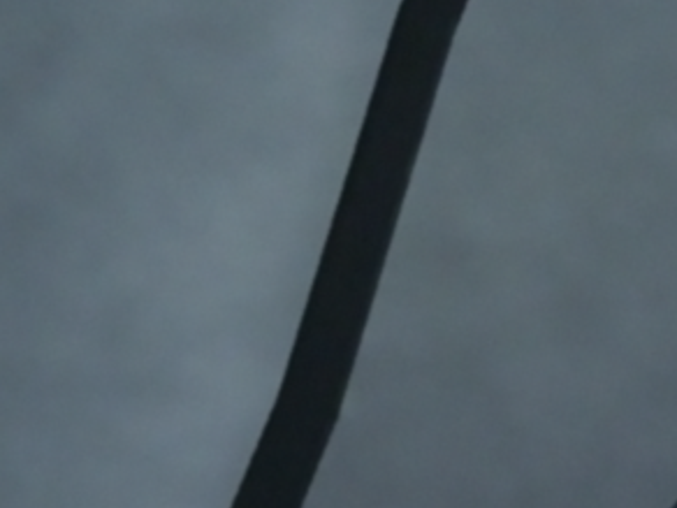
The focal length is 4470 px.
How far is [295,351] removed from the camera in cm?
48.7

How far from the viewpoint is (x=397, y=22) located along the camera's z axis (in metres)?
0.508

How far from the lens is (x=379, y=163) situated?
498 mm

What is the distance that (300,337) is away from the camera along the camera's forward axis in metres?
0.488
